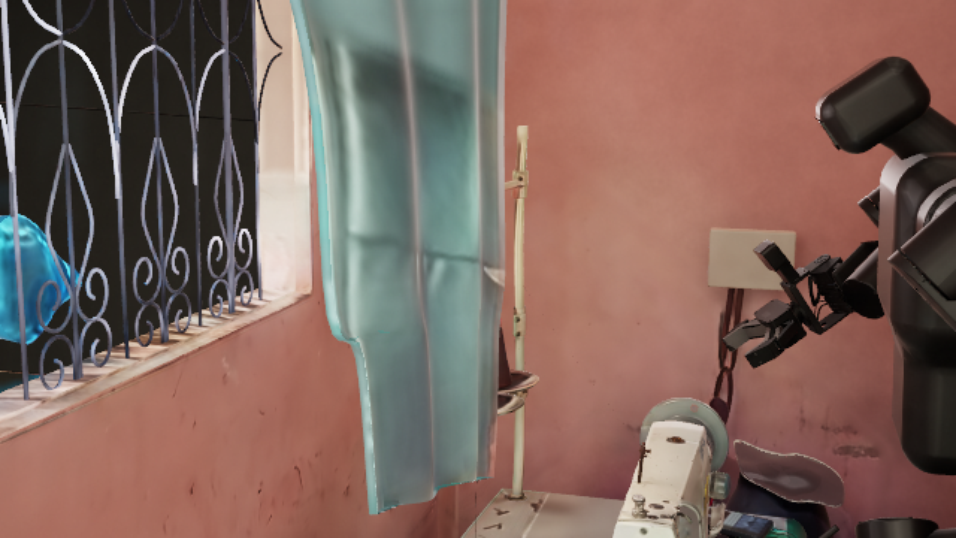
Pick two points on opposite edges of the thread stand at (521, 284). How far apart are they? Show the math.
Real size ≈ 62.7 cm
Edges: (514, 500), (527, 137)
Apparent size = √((527 − 514)² + (500 − 137)²) = 363 px
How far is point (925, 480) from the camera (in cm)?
223.6
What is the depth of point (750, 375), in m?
2.291
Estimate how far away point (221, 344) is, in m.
1.378
